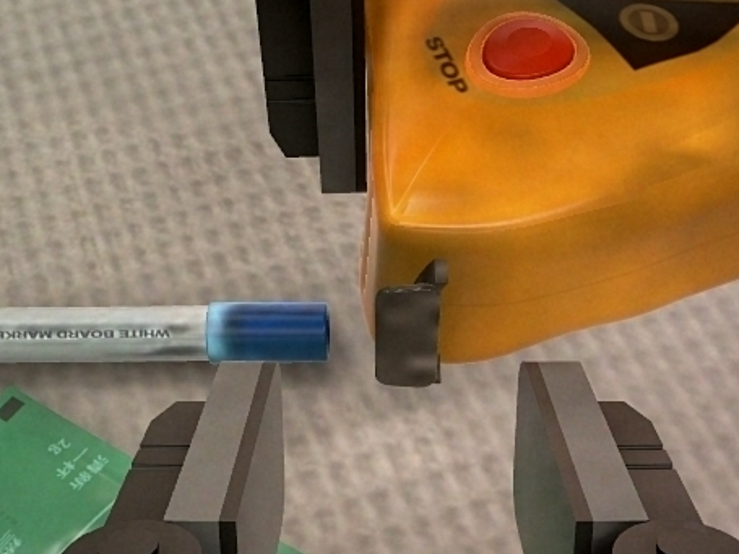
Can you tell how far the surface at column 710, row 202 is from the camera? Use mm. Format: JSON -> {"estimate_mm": 133}
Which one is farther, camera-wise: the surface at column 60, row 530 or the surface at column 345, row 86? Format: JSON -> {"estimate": "surface at column 60, row 530"}
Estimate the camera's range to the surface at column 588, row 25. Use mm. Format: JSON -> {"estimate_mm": 137}
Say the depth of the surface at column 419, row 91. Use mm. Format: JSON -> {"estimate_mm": 131}
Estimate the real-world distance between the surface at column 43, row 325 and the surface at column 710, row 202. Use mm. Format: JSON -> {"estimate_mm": 213}
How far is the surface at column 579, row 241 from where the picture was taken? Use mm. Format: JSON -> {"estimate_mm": 126}
